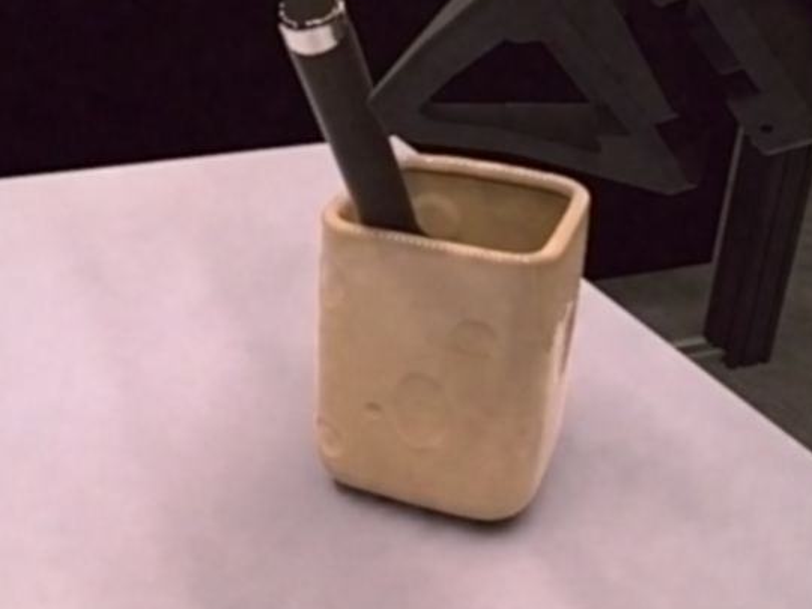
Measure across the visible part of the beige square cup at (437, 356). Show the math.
True size ~ 13.1 cm
Edges: (419, 505), (462, 159)
Size in the image = sqrt((462 - 419)**2 + (505 - 159)**2) = 349 px
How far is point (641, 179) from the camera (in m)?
0.24
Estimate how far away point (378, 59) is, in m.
1.54
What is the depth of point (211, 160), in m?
0.74
